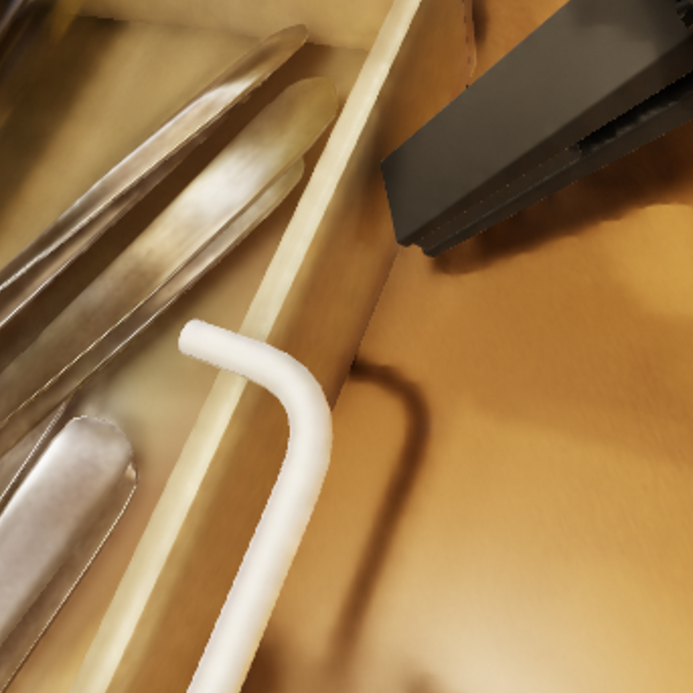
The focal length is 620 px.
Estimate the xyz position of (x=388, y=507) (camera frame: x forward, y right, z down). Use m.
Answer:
(0.165, 0.010, 0.040)

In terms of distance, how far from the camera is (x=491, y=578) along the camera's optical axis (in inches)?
6.07

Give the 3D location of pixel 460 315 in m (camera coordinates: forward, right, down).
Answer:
(0.176, 0.031, -0.010)

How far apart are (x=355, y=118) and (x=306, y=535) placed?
106 millimetres

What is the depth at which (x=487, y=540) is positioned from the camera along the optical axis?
0.515 feet

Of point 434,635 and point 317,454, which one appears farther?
point 434,635

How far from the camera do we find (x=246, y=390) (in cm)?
12.4

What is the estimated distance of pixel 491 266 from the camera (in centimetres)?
17.8

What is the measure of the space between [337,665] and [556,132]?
0.129m

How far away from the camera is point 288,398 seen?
0.095 m

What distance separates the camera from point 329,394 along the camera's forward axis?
0.552 ft

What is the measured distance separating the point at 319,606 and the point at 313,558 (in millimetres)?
11

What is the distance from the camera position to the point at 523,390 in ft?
0.543

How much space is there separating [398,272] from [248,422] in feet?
0.247

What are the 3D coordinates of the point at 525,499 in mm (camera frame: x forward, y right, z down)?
(158, 42, 36)

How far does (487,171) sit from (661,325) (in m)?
0.070

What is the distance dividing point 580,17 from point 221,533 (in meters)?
0.123

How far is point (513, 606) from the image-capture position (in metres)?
0.151

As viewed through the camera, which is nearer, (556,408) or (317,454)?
(317,454)

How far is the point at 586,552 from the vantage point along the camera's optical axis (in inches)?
5.96
